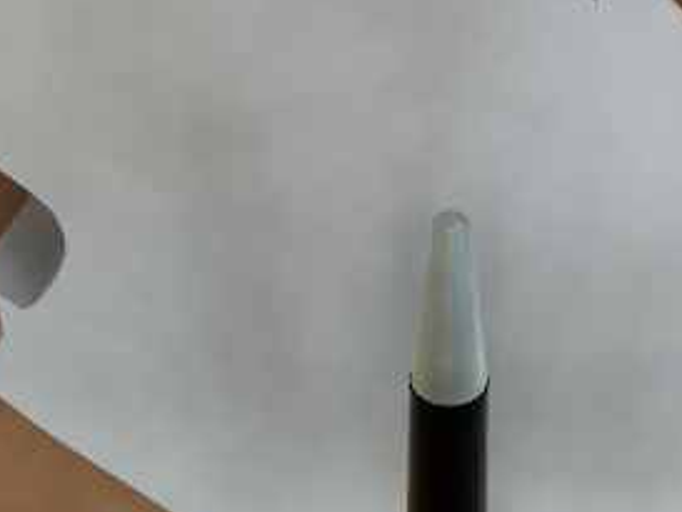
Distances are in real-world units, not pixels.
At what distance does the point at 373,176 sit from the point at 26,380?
0.227 feet

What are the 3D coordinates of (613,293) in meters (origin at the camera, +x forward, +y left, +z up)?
(0.106, -0.036, -0.005)

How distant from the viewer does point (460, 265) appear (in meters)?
0.072

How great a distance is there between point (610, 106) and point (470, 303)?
0.108 ft

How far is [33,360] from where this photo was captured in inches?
4.94

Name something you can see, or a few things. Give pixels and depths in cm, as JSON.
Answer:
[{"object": "black pen", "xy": [463, 475], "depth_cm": 8.5}]

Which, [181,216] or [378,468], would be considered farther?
[378,468]

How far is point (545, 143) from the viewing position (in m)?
0.094

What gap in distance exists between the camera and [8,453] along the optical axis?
0.185m

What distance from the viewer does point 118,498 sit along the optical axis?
190 mm

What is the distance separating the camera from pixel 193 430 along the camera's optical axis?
13.1 centimetres

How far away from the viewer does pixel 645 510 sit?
13.1 cm

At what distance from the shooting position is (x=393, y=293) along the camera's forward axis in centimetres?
11.0

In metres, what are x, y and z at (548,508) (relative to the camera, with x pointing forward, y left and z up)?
(0.133, -0.035, -0.043)

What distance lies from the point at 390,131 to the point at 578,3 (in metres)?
0.026

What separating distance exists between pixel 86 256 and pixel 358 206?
0.039 meters
